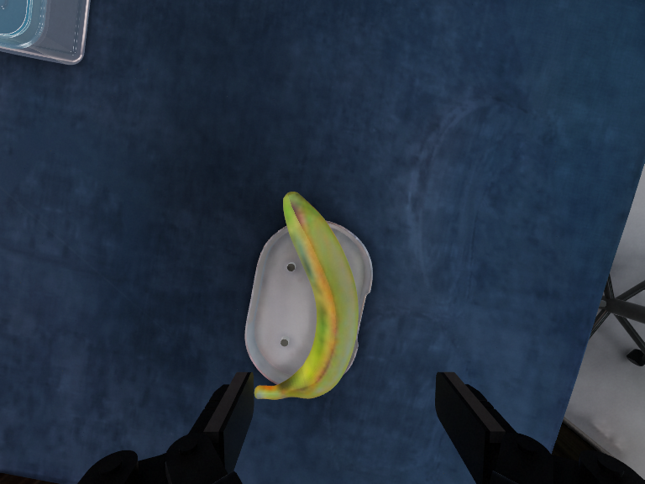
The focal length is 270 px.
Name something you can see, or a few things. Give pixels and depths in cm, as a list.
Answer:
- yellow banana (328, 260): 21.6 cm
- clear plastic container (67, 34): 22.1 cm

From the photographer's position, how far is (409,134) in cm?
25.3

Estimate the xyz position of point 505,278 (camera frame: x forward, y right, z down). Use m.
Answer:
(0.265, 0.182, 0.036)

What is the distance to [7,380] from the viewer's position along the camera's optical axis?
0.272 metres

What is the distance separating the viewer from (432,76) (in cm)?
24.8

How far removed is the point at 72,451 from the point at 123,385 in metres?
0.093

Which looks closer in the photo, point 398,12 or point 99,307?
point 398,12

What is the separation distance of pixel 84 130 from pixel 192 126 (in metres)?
0.102

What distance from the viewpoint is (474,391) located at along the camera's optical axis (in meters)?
0.113

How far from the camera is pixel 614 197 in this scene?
0.259 meters

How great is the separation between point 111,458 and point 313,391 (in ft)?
0.600

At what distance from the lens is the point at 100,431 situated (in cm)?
27.7

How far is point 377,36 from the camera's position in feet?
0.804

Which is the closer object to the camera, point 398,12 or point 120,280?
point 398,12

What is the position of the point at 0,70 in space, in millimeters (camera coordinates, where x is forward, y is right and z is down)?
(246, -297, -159)

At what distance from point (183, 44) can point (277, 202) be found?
0.549 ft

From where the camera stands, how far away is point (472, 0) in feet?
0.796

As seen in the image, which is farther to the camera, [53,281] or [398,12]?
[53,281]
